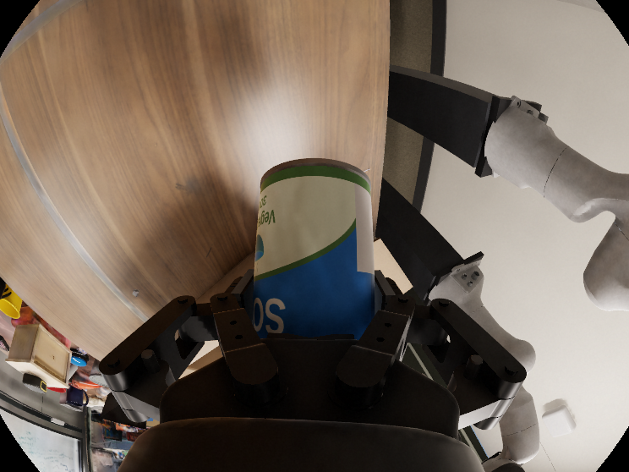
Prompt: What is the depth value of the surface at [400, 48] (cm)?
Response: 97.9 cm.

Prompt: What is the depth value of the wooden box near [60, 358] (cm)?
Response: 34.8 cm.

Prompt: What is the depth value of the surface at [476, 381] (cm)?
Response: 6.0 cm.

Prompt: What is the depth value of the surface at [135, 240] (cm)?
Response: 29.0 cm.

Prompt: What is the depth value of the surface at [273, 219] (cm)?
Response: 11.6 cm.

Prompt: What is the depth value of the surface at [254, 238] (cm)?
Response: 36.3 cm.

